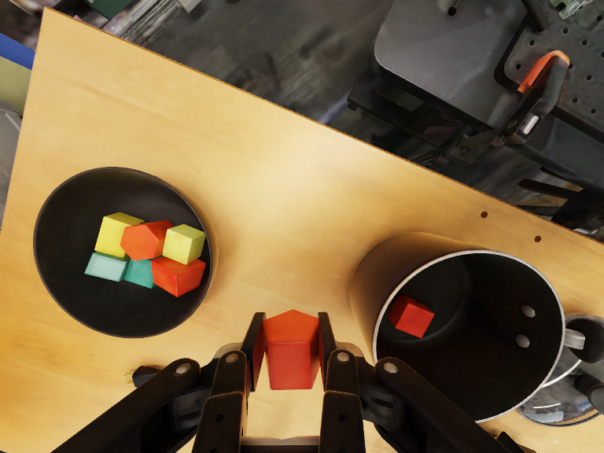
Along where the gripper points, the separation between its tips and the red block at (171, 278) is 8.6 cm.
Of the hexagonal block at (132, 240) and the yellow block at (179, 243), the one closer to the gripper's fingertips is the yellow block.
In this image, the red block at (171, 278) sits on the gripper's left.
